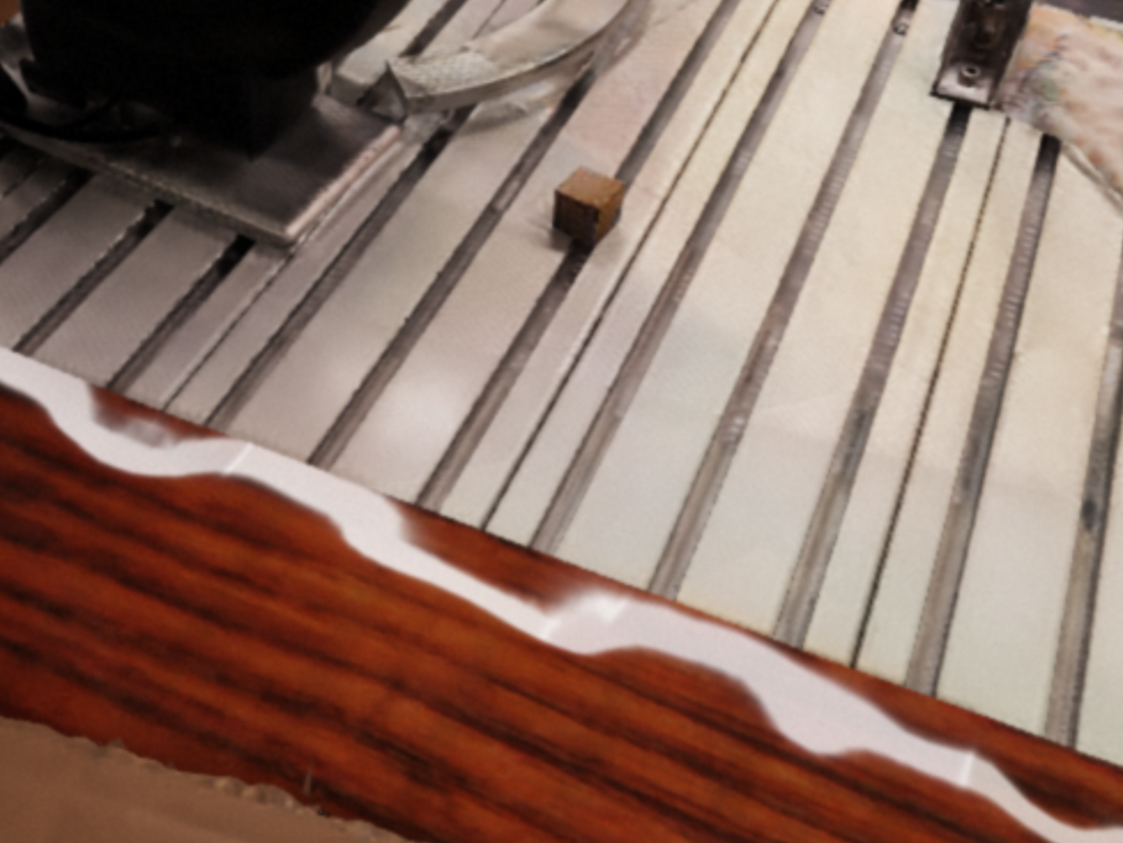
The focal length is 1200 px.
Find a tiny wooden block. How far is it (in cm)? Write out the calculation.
Location: (583, 210)
Endpoints: (573, 236), (602, 173)
Size in pixels = sqrt((602 - 573)^2 + (236 - 173)^2) = 69 px
True size: about 2.7 cm
Distance = focal length * true size / size in pixels = 1200 * 2.7 / 69 = 47.0 cm
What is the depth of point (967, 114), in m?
0.557
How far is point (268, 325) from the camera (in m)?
0.440
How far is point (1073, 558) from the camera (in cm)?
39.8
